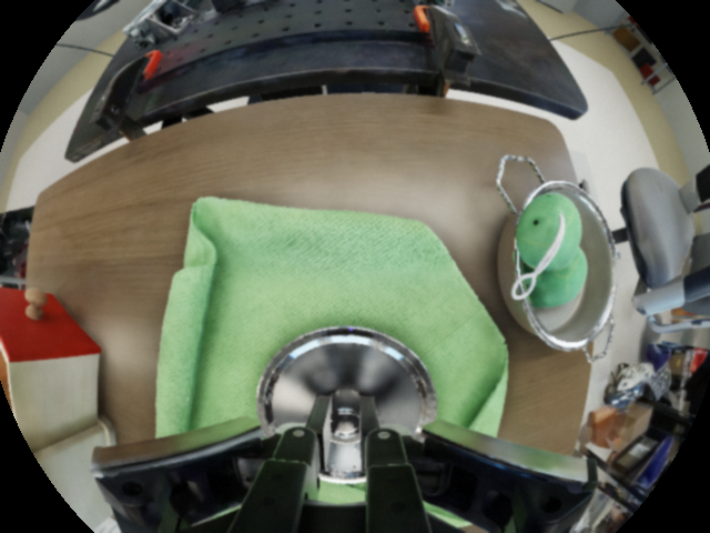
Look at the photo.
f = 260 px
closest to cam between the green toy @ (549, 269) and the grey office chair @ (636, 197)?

the green toy

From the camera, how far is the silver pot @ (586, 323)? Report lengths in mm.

roughly 114 millimeters

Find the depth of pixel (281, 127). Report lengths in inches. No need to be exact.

roughly 6 inches

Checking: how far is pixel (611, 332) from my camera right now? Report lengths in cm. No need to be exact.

roughly 11 centimeters

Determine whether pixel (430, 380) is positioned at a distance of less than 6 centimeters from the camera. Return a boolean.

false

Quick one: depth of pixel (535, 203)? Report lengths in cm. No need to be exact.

roughly 10 centimeters

